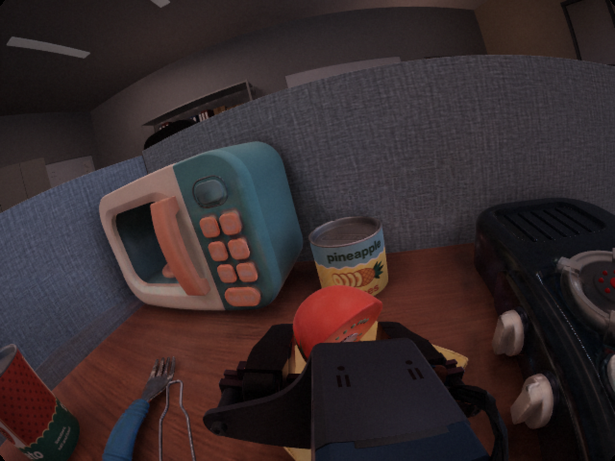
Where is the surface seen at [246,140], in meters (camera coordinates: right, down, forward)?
(-0.071, -0.105, 0.288)

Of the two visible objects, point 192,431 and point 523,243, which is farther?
point 523,243

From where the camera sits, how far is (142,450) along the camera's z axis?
10.2 centimetres

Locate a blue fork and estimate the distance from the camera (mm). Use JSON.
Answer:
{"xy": [121, 448], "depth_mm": 89}

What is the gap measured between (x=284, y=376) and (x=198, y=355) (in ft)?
0.472

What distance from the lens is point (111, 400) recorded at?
144 millimetres

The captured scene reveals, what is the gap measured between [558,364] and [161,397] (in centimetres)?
24.6

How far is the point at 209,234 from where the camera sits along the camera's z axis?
21.1 cm

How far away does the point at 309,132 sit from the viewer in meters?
0.266

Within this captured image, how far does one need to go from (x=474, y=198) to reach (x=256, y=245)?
9.02 inches

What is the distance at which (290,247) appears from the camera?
0.261m

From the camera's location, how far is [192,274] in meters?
0.217

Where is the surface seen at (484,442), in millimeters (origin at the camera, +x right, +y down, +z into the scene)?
(86, 103, 76)

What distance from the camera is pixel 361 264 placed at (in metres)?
0.206

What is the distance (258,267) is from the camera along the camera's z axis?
0.216 m

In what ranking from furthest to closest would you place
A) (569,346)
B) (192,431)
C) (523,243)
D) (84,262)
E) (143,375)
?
(84,262)
(143,375)
(523,243)
(192,431)
(569,346)

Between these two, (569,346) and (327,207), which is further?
(327,207)

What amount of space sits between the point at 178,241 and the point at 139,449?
169mm
